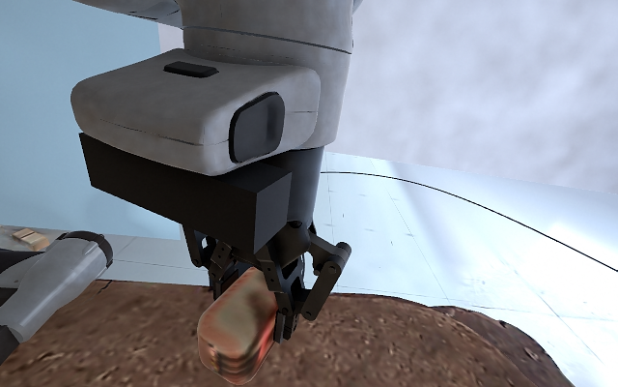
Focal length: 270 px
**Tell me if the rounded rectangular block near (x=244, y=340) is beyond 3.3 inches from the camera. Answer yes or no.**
yes

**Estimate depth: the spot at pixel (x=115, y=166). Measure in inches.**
4.4

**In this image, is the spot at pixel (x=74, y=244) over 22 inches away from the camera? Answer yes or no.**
no

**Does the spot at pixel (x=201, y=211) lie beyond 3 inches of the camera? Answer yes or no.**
yes

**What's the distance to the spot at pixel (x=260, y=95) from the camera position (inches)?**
3.7

